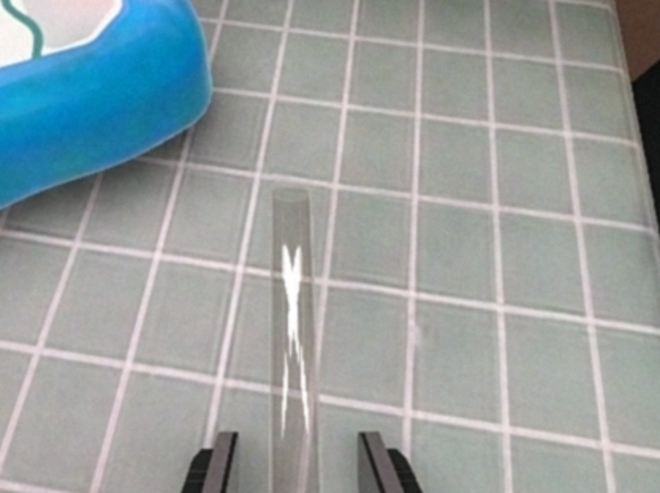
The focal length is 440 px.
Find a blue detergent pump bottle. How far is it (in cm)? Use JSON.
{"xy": [46, 87], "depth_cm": 15.1}
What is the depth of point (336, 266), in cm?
19.7
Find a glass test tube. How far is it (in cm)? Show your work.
Pixel: (288, 266)
Edges: (269, 389), (319, 389)
Apparent size = 319 - 269 = 50 px
Physical size ≈ 1.9 cm
Depth = focal length × physical size / apparent size = 440 × 1.9 / 50 = 16.7 cm
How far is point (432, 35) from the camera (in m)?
0.249
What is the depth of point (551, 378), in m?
0.179
